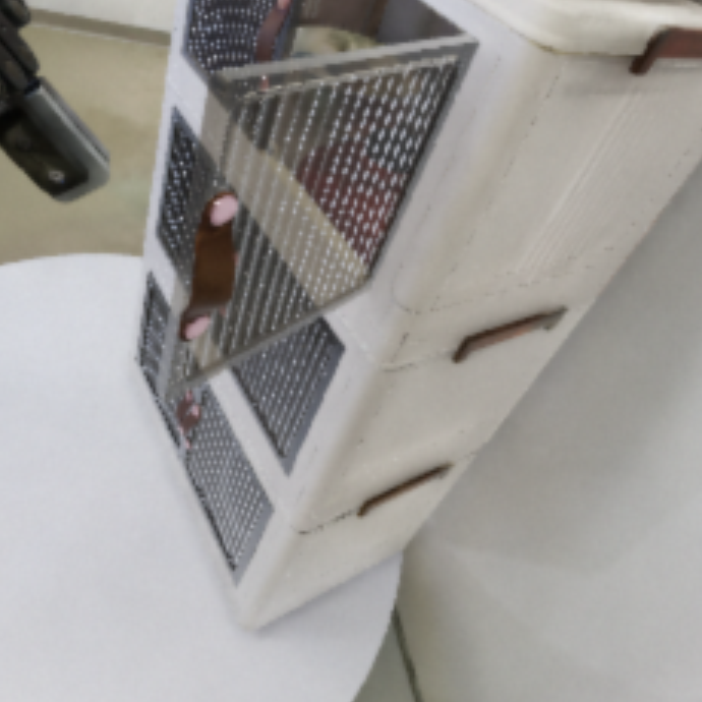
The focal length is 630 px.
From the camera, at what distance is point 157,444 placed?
1001mm

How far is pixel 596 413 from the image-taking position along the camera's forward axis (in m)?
0.702

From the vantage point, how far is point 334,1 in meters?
0.743

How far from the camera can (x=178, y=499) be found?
95.8 cm

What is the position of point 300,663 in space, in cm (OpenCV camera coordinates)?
(-7.1, 38.4, 87.8)

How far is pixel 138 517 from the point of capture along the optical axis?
92.2 centimetres

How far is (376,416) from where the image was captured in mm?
555

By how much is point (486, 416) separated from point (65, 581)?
0.568 meters

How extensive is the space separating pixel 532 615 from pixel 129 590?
50.1cm

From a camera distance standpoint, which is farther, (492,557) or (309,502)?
(492,557)

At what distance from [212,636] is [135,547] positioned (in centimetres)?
15.2

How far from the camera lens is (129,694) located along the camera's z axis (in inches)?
31.25

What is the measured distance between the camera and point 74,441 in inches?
37.77

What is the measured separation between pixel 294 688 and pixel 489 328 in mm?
563

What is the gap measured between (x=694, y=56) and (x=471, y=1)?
0.507ft

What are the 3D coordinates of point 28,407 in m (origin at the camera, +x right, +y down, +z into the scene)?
(-0.499, 0.076, 0.968)

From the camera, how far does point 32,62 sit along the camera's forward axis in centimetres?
17.2

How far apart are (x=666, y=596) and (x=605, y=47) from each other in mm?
515

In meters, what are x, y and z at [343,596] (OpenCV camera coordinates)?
(-0.018, 0.329, 0.952)
